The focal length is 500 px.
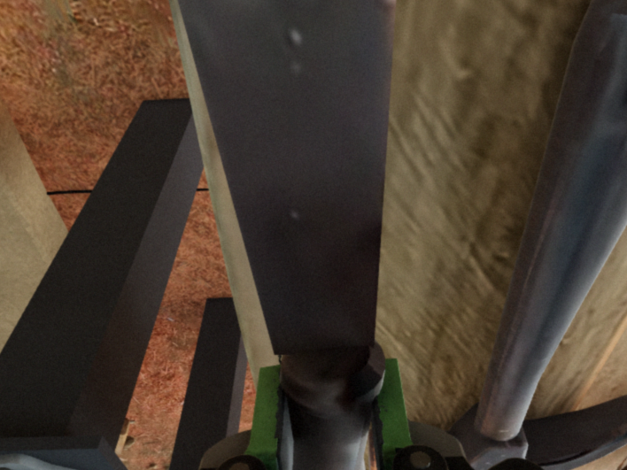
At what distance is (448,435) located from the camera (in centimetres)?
12.0

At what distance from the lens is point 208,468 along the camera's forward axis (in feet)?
0.384

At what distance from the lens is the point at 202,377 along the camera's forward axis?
1241mm

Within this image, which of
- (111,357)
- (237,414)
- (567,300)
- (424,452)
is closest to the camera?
(424,452)

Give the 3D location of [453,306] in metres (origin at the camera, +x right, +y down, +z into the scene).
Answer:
(0.062, 0.032, 0.221)

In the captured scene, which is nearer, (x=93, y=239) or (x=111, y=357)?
(x=111, y=357)

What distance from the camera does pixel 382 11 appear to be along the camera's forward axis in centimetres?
8.3

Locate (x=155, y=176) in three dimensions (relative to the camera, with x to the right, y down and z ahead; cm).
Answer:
(-25.6, -9.5, 82.1)

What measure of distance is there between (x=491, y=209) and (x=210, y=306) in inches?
51.01

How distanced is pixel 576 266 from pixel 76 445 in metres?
0.437

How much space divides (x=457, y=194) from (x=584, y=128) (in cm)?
5.0

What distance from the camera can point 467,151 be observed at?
167 millimetres

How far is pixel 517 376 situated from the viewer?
0.214 m

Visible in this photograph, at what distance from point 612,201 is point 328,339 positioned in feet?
0.307

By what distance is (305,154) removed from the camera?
0.098m

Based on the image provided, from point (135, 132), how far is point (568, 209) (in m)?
0.899

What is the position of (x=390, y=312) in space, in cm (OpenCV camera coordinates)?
(3.5, 3.5, 22.4)

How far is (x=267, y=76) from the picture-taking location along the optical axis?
0.292ft

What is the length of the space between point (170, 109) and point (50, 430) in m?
0.661

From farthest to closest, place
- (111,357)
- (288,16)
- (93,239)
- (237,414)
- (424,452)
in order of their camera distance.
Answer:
(237,414), (93,239), (111,357), (424,452), (288,16)

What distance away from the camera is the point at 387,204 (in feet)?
0.599

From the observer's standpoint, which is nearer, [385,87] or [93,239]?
[385,87]

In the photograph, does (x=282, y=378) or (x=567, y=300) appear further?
(x=567, y=300)
